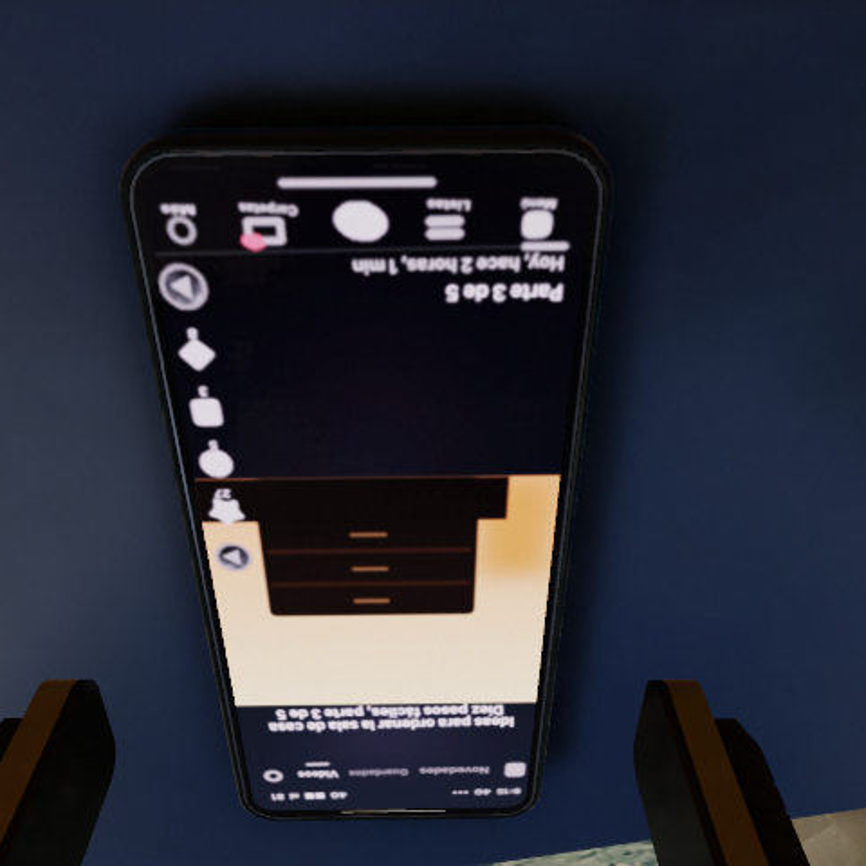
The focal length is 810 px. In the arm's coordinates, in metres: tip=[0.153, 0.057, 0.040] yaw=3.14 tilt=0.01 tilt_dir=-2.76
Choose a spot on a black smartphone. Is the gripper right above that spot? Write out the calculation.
Black smartphone: at (334, 576)
Spot straight below the gripper: (380, 557)
Error right in the image ≈ -0.009 m
Error up in the image ≈ -0.005 m
Image right, in the arm's axes = (cos(yaw), sin(yaw)) = (cos(3.14), sin(3.14)) = (-1.000, 0.002)
Image up, in the arm's axes = (-sin(yaw), cos(yaw)) = (-0.002, -1.000)
Move = error right · image right + error up · image up = -0.009 · (-1.000, 0.002) + (-0.005) · (-0.002, -1.000) = (0.009, 0.005) m
New position = tip + move = (0.153, 0.057) + (0.009, 0.005) = (0.162, 0.062) m
Length of the move = √(0.009² + 0.005²) = 0.010 m
Lined up (within 0.02 m)? 0.010 < 0.02, so yes
